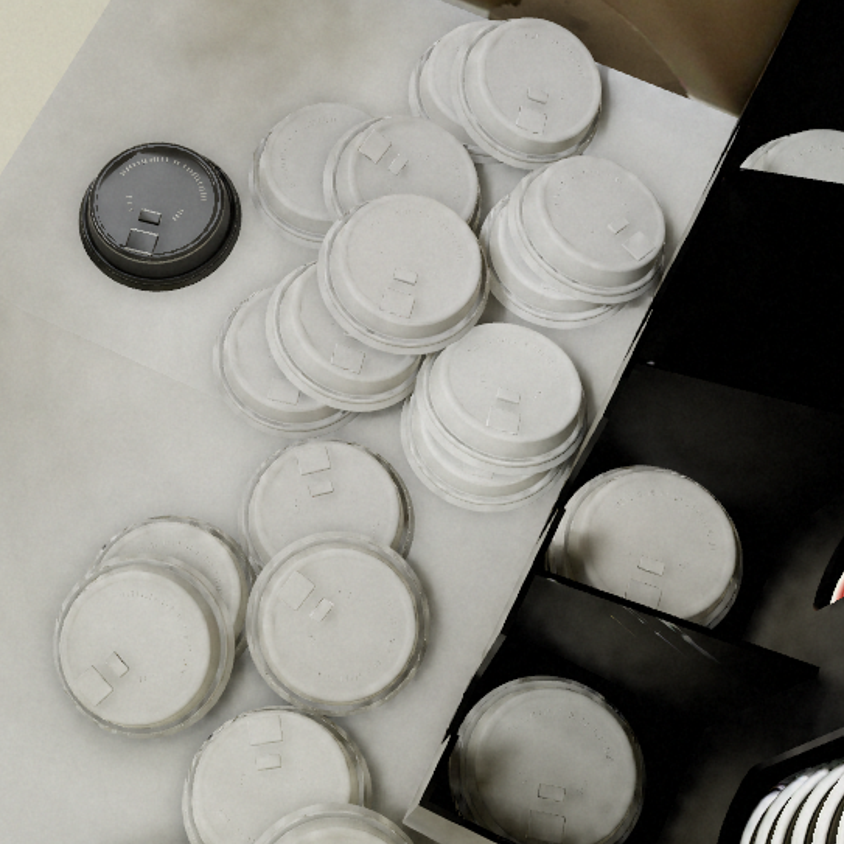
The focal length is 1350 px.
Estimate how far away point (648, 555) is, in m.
0.59
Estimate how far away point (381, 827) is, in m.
0.57
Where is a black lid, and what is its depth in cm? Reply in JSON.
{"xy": [126, 226], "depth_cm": 68.0}
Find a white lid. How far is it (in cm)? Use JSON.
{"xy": [366, 498], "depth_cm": 63.2}
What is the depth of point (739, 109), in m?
0.71
